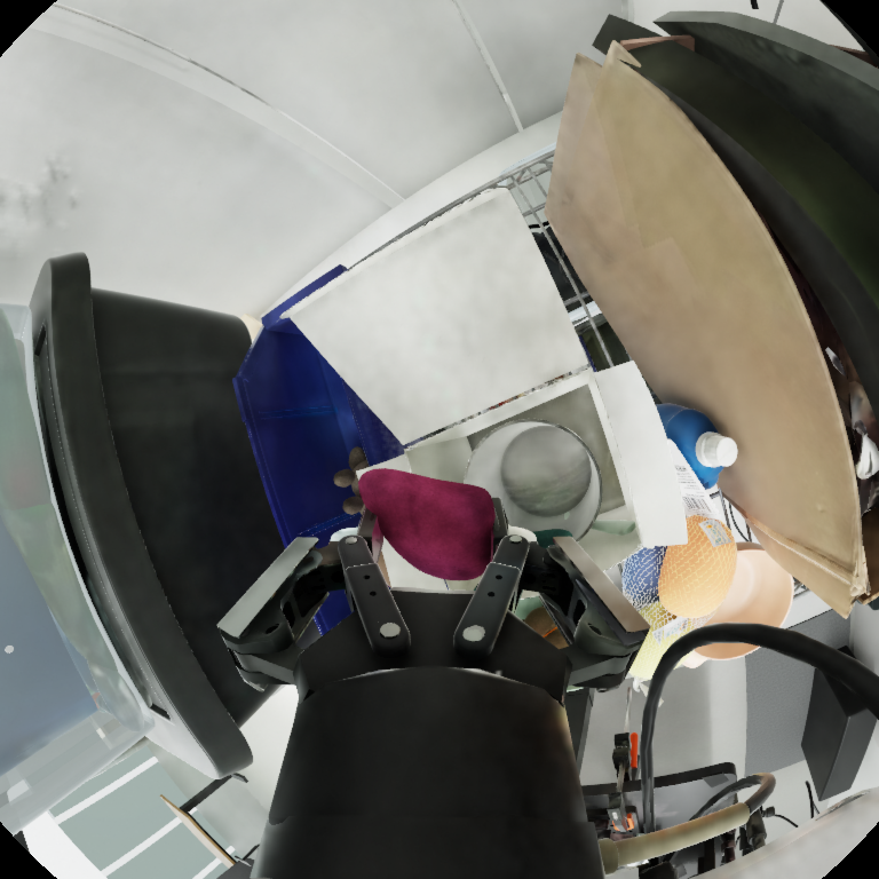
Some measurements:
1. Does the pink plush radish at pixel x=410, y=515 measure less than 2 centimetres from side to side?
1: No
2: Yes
1: No
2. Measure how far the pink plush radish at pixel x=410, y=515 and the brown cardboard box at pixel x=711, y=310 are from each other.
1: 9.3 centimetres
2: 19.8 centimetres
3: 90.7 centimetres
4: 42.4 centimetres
2: 19.8 centimetres
